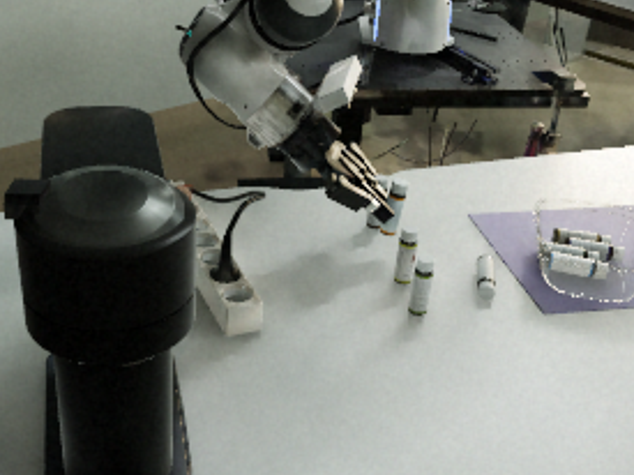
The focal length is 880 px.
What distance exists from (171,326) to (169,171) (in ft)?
7.893

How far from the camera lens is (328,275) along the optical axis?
3.822 feet

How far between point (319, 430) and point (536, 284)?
16.41 inches

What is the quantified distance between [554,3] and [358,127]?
96.5cm

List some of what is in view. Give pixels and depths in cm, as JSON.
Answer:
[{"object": "black coffee machine", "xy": [130, 287], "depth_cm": 62.8}]

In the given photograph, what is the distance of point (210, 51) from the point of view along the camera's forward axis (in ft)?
3.551

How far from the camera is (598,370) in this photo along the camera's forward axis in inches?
40.80

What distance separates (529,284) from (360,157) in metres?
0.281

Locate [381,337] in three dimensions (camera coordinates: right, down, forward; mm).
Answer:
(77, 120, 1056)

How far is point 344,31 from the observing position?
190.6cm

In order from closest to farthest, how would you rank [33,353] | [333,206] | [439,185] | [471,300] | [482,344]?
[33,353] → [482,344] → [471,300] → [333,206] → [439,185]

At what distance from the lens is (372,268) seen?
1188mm

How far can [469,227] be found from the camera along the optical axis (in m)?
1.308

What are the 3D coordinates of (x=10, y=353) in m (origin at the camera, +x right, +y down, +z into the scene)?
(-0.344, 0.130, 0.973)

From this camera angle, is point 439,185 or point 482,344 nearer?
point 482,344

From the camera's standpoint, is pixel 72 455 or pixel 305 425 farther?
pixel 305 425

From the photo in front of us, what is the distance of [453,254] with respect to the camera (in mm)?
1236

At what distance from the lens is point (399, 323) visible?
108.3 cm
